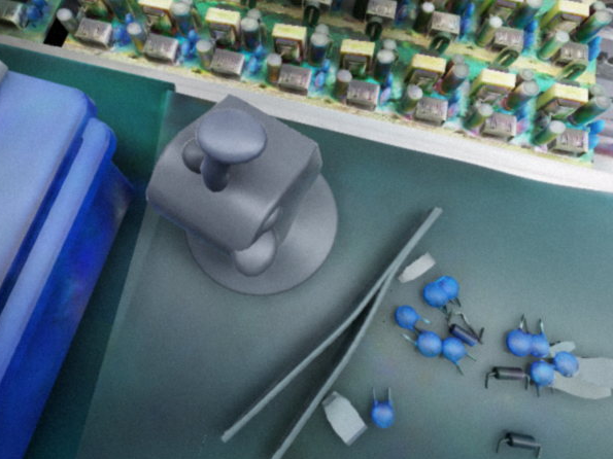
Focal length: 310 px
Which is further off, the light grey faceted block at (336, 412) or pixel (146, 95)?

Pixel (146, 95), it's more distant.

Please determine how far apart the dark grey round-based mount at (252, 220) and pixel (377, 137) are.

About 91 millimetres apart.

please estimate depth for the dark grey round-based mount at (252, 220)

Maybe 63 millimetres.

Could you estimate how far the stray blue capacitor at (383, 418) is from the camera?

That's 98 millimetres.

